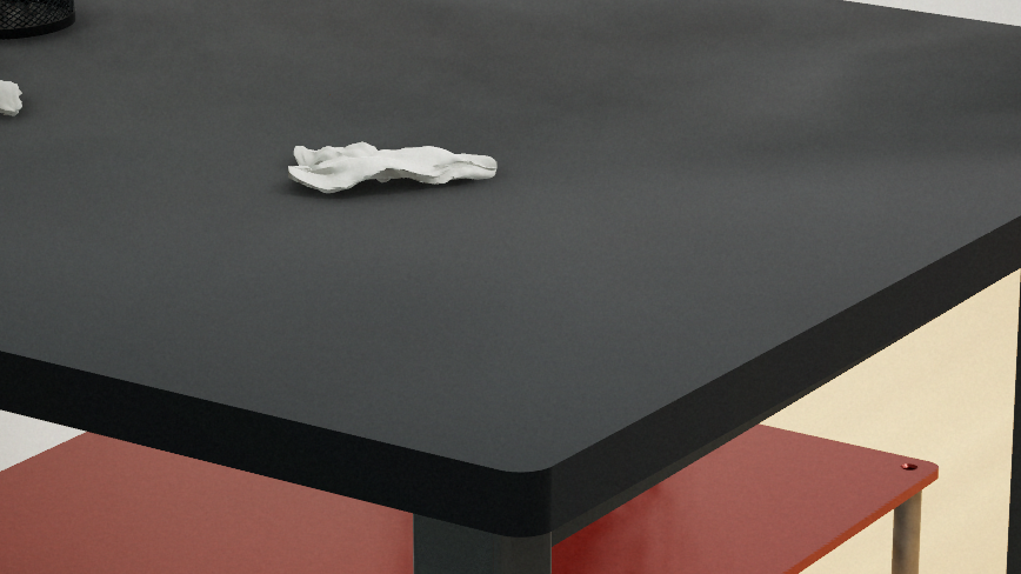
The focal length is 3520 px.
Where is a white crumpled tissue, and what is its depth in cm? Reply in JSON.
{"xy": [424, 161], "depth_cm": 159.1}
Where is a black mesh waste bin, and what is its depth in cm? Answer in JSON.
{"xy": [8, 13], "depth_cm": 184.8}
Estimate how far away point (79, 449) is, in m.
2.590
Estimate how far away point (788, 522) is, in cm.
244.7
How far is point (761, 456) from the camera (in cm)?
256.8
